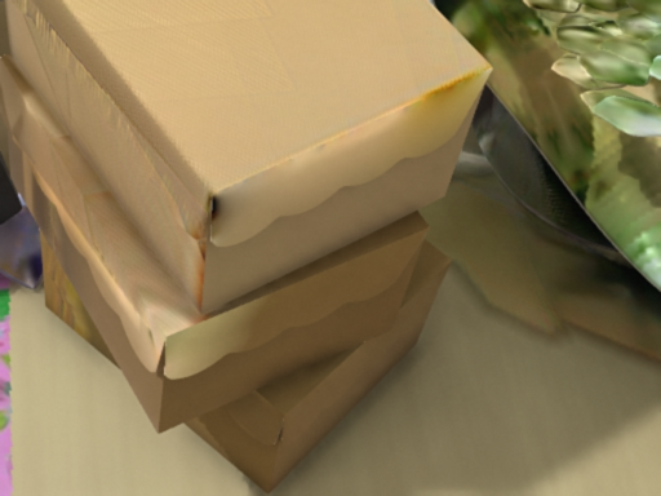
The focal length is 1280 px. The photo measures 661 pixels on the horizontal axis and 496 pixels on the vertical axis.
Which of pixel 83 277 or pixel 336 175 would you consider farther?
pixel 83 277

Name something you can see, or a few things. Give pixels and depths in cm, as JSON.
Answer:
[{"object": "brown box", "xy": [353, 283], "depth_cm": 47.5}]

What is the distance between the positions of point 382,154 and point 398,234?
0.06 metres

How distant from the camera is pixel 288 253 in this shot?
1.454ft

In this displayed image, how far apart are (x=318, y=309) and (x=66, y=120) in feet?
0.38

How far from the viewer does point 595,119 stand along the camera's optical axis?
0.54 meters

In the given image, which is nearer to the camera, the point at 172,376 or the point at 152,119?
the point at 152,119

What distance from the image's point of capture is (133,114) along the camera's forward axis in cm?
40.7

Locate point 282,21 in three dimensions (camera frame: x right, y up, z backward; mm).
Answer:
(-16, 76, -428)

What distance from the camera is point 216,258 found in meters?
0.41

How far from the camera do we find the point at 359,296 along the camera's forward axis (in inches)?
19.10

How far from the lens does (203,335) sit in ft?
1.45

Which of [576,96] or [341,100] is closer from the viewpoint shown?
[341,100]

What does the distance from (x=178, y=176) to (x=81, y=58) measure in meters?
0.06

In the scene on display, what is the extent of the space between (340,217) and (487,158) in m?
0.25

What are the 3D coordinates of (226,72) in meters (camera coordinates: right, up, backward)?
(-0.033, 0.056, -0.411)

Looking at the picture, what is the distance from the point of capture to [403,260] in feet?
1.59

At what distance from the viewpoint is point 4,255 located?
60.5 cm
